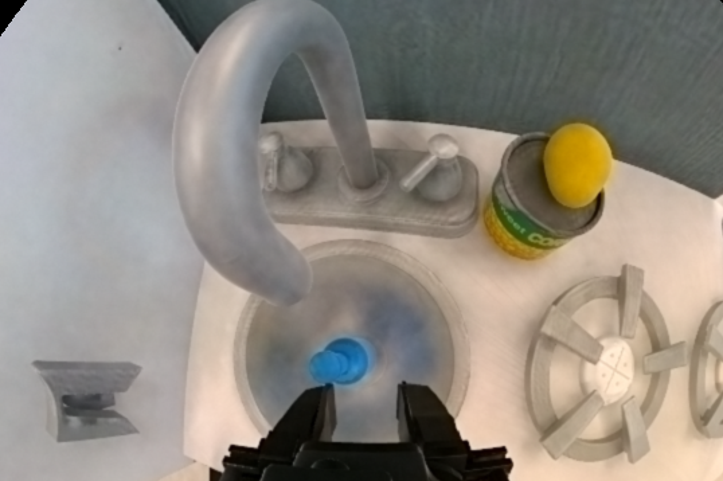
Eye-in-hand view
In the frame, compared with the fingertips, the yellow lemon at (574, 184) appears higher.
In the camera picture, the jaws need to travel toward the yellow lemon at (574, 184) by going up.
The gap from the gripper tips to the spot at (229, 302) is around 13.7 cm.
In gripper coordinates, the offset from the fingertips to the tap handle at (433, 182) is 3.7 cm to the right, 9.7 cm up and 6.5 cm forward.
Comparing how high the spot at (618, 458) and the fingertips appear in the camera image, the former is lower.
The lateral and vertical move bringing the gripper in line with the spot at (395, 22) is 1.6 cm to the right and 19.4 cm up.
